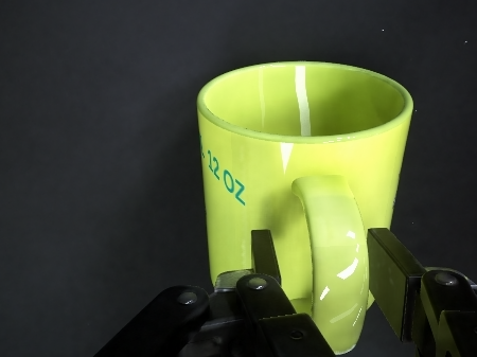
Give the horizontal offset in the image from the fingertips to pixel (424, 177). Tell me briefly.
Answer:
About 3.1 inches right.
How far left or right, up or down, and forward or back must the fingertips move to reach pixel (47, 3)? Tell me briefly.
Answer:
Should be 4.6 inches left, 3.6 inches up and 2.7 inches forward.
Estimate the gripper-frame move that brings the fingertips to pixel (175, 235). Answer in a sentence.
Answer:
Using the gripper's own axes, the move from the fingertips to pixel (175, 235) is 2.5 inches left, 1.5 inches down and 4.1 inches forward.
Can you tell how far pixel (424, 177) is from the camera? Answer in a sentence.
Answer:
I'd say 10.3 inches.
